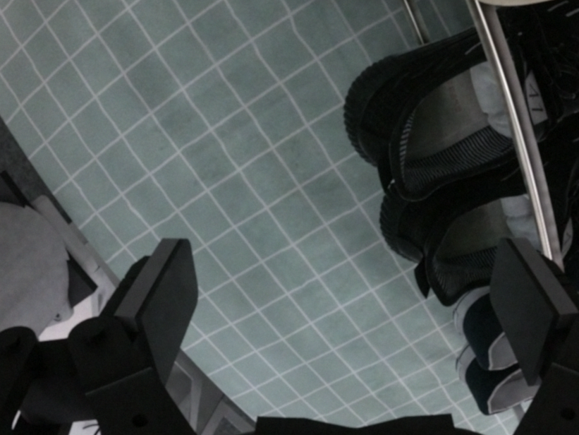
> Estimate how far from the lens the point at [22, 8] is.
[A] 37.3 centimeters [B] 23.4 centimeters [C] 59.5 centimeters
A
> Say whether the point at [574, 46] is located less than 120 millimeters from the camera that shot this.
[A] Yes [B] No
B
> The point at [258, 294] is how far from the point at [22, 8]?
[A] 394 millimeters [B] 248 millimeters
A
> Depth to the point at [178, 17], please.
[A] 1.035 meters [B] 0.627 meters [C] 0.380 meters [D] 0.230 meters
C
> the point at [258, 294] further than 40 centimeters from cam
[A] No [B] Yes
B
